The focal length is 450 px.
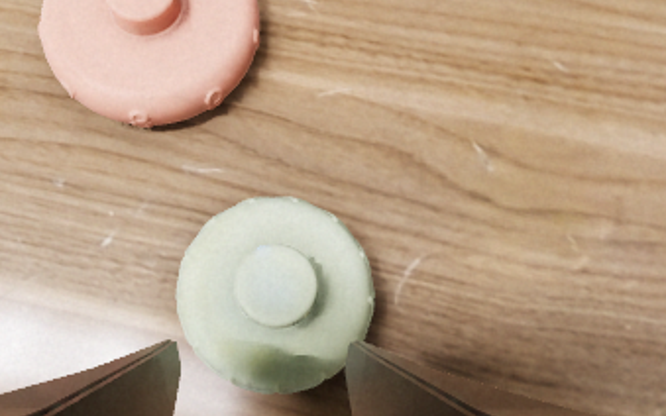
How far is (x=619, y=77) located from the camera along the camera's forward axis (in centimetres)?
20.9

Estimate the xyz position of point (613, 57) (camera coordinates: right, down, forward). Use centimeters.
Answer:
(11.1, -6.0, 21.2)

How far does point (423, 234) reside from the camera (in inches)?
6.93

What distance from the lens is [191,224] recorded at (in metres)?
0.163

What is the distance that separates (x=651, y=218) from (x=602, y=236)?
0.021 meters

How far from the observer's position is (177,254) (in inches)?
6.27

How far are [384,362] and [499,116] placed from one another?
14.0 centimetres

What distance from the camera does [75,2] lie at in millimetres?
165

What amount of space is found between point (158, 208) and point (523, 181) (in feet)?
0.459

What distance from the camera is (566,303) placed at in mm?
176

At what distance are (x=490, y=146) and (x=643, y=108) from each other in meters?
0.065

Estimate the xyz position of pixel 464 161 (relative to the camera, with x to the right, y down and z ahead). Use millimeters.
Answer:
(48, -17, 188)

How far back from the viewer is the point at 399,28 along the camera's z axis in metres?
0.202

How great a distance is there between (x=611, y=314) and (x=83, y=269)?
0.626ft

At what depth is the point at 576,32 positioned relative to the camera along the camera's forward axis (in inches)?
8.40

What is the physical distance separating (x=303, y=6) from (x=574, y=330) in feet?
0.538

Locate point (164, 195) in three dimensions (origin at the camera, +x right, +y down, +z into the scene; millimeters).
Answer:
(-66, -5, 165)

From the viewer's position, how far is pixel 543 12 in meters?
0.214
